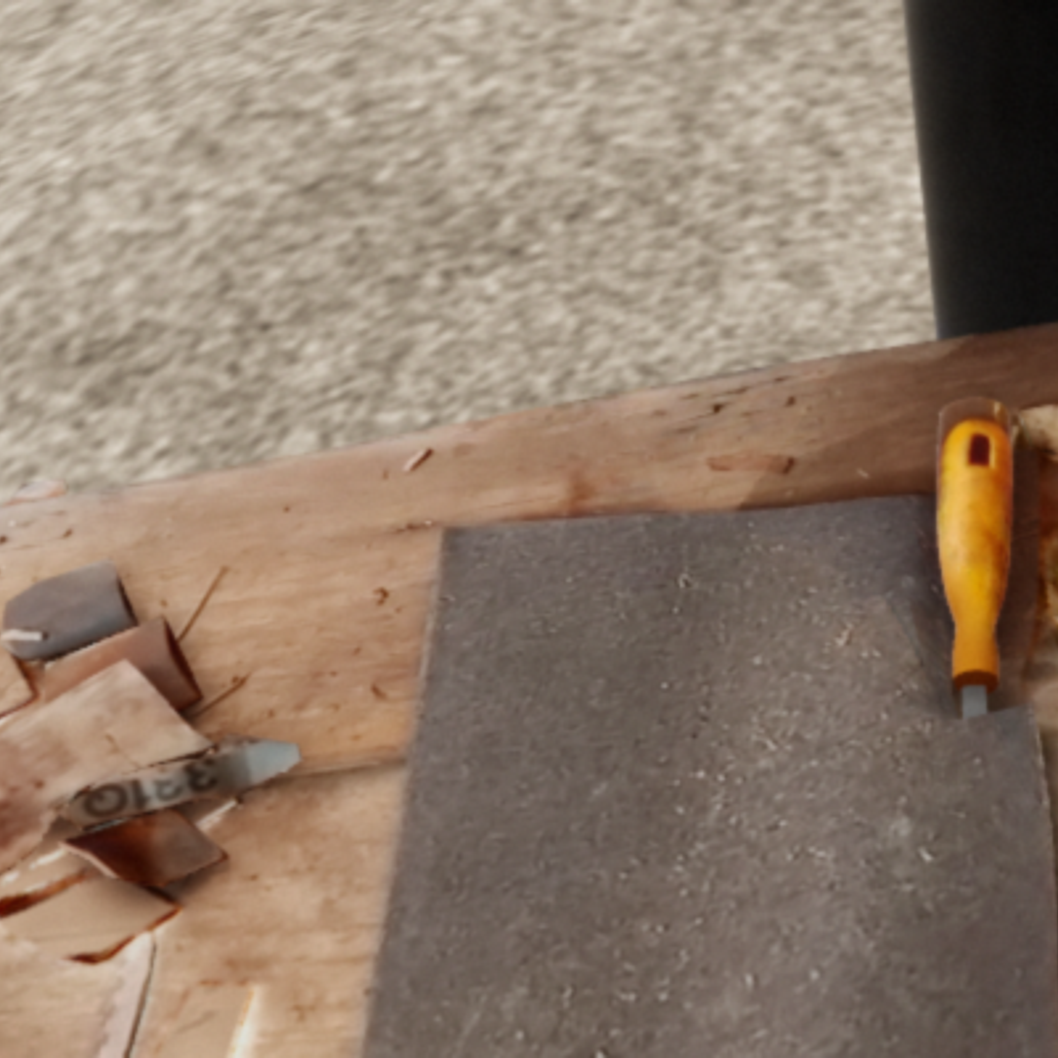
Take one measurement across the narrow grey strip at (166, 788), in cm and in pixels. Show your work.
True size ≈ 6.9 cm
Edges: (72, 823), (291, 743)
Size in the image = √((291 - 72)² + (823 - 743)²) = 233 px
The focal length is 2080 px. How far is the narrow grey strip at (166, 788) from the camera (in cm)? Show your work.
Depth = focal length × true size / size in the image = 2080 × 6.9 / 233 = 61.6 cm
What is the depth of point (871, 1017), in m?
0.529
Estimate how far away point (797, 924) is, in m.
0.550
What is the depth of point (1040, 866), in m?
0.537
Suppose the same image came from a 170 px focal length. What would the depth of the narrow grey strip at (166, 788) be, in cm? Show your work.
Depth = focal length × true size / size in the image = 170 × 6.9 / 233 = 5.0 cm
